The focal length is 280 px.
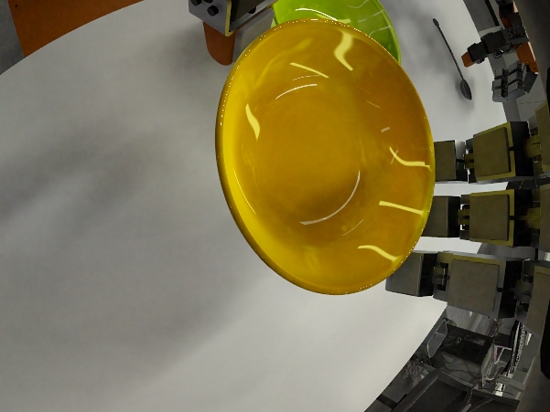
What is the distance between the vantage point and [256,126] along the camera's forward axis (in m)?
0.153

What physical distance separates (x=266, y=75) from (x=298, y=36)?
2.8 cm

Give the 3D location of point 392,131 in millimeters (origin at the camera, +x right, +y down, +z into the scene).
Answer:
(83, -54, 183)

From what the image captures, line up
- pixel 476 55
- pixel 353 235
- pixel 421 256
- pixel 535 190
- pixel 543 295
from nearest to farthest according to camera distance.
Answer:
pixel 543 295
pixel 535 190
pixel 421 256
pixel 353 235
pixel 476 55

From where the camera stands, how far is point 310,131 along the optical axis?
0.173 metres

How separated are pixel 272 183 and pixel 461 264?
0.120m

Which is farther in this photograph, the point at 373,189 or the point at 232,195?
the point at 373,189

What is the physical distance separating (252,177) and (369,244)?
0.085 meters

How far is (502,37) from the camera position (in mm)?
327

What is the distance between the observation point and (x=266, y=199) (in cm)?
15.7

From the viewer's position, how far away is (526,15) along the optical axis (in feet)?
0.028

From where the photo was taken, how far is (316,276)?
137 millimetres

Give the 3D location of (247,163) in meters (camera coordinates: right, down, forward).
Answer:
(-0.015, -0.023, 0.149)

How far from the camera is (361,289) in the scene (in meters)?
0.140

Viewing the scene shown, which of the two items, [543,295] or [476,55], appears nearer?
[543,295]

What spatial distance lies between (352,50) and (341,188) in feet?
0.299

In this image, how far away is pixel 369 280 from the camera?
0.146 m
